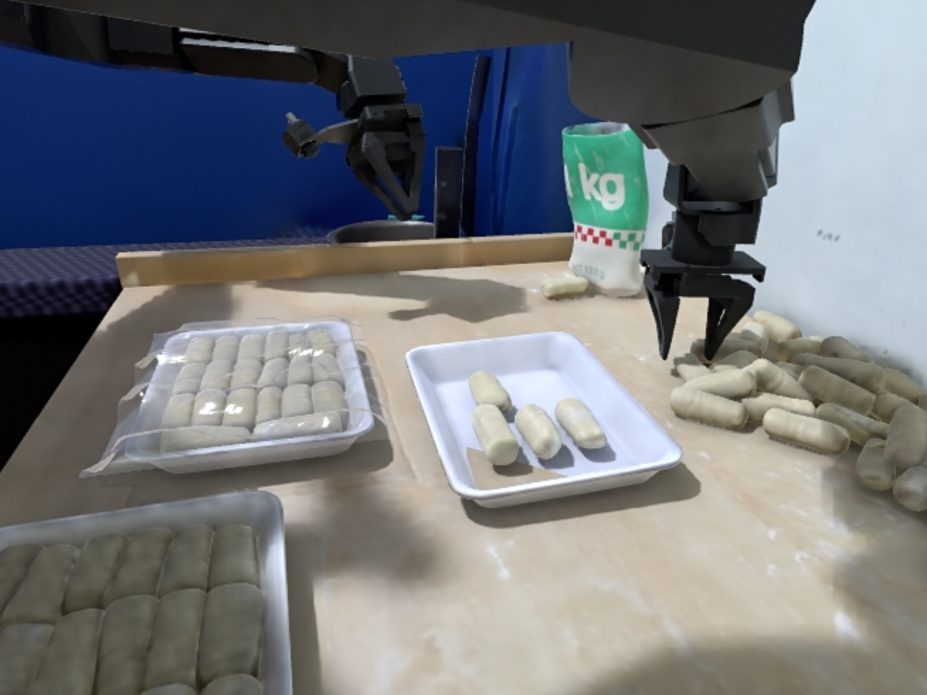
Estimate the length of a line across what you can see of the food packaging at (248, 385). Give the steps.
Actual size ≈ 19.9 cm
Edge pixels: (119, 402), (376, 370)
Apparent size = sqrt((376 - 119)^2 + (402 - 370)^2) = 259 px
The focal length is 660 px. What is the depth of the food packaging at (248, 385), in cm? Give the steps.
Distance from the camera = focal length * actual size / apparent size = 660 * 19.9 / 259 = 50.7 cm
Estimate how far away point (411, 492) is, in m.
0.469
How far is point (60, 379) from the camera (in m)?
1.079
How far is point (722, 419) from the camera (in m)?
0.558
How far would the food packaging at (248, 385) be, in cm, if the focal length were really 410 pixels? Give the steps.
Distance from the camera = focal length * actual size / apparent size = 410 * 19.9 / 259 = 31.5 cm
